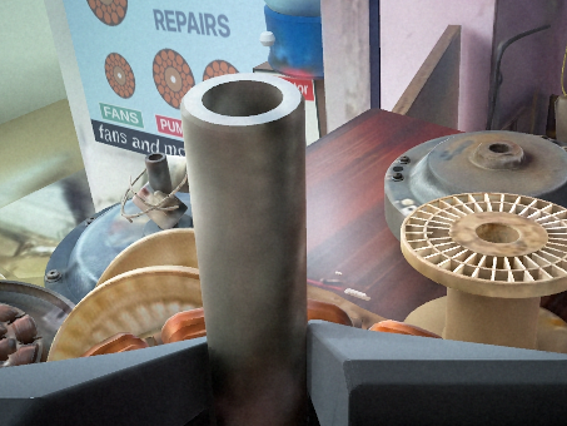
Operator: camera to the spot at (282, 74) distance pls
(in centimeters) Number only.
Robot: 171.6
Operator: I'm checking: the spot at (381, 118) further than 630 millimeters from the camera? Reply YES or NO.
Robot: YES
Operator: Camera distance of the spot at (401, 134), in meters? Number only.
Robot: 0.818
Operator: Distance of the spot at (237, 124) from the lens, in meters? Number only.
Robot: 0.085
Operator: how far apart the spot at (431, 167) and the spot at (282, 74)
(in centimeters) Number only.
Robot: 114.9
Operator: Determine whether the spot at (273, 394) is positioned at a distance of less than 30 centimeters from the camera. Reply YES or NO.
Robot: YES
